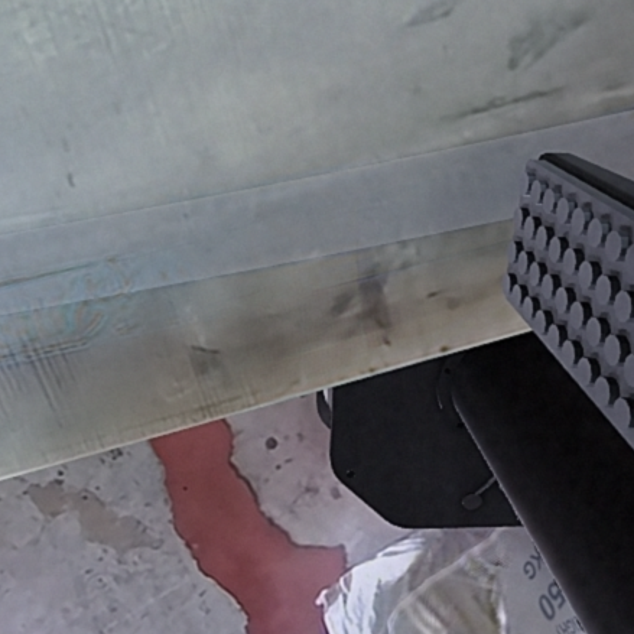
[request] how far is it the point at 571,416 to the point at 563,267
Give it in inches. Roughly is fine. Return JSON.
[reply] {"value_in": 29}
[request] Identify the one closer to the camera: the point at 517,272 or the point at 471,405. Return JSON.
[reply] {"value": "point at 517,272"}
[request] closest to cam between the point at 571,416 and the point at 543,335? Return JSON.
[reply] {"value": "point at 543,335"}
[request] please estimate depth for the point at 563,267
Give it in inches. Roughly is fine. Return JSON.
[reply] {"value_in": 3}
